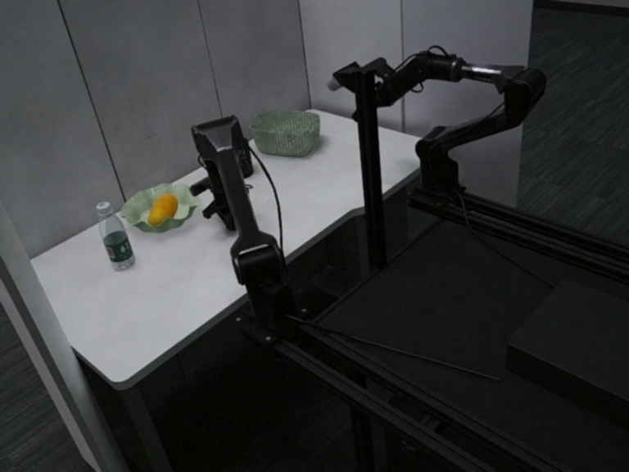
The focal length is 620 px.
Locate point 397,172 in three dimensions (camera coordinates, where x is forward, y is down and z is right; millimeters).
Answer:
(1806, -185, 242)

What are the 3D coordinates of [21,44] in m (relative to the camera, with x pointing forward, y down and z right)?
(1.465, -0.453, -0.693)

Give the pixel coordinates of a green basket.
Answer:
(271, 145)

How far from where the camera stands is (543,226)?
58.63 inches

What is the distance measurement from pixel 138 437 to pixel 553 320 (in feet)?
3.94

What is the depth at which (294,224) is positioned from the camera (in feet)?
5.39

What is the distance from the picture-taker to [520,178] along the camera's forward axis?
3105 millimetres

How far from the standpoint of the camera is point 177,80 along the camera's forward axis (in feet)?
5.95

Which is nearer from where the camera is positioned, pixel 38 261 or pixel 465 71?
pixel 465 71

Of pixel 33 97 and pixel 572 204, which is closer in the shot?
pixel 33 97

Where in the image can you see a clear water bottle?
(116, 242)

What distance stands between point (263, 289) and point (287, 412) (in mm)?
972

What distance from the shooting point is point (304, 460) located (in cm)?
191.5

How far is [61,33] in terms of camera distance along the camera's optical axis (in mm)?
1524

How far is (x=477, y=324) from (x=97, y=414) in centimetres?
80.9

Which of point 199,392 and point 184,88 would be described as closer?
point 184,88

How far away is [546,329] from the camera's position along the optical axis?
1146mm

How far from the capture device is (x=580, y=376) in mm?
1048

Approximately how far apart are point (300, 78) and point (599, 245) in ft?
3.90
